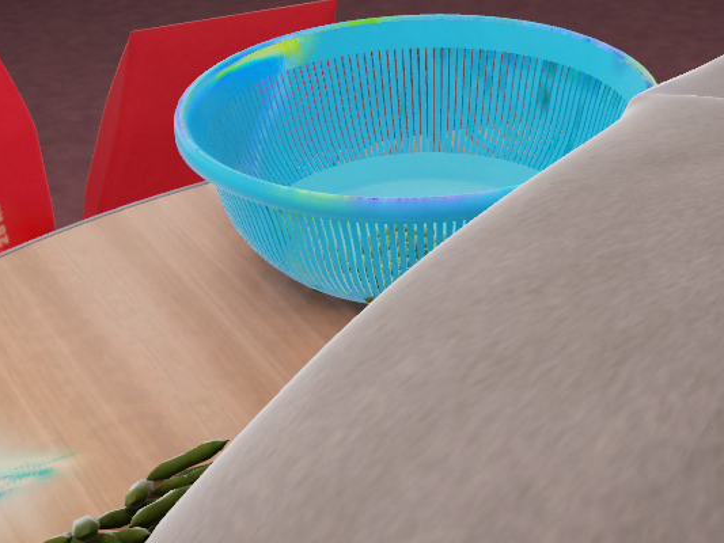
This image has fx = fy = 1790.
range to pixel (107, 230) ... 112.3 cm
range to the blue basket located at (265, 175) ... 112.7 cm
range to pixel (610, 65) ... 109.7 cm
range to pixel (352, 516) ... 59.3 cm
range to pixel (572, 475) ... 55.7 cm
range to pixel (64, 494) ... 86.5 cm
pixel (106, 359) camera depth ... 98.0 cm
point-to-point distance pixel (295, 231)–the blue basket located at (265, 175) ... 15.8 cm
